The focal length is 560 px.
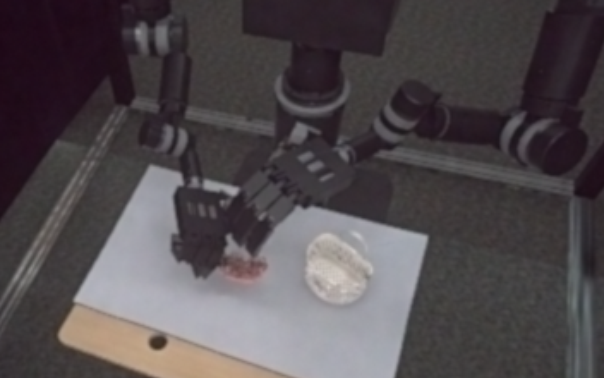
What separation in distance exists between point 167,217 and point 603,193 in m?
1.926

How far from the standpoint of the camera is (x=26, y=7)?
2191 mm

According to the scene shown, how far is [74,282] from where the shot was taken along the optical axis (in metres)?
2.144

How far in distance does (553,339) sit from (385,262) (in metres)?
1.006

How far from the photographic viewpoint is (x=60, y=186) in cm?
246.7

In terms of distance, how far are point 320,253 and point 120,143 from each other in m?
1.548

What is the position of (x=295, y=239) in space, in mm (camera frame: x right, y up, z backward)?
(-22, -139, -1544)

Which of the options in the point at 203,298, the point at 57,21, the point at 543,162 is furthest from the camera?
the point at 57,21

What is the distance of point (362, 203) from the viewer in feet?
6.545

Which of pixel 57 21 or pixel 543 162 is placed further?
pixel 57 21

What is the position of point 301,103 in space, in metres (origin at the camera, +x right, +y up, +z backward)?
(-0.013, 0.192, -1.388)

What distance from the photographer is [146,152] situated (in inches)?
104.18

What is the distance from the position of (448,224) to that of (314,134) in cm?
148.3

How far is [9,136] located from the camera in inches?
88.21

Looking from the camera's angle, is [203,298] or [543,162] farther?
[203,298]

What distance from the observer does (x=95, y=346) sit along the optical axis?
4.274ft

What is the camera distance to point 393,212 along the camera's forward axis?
251.6 centimetres
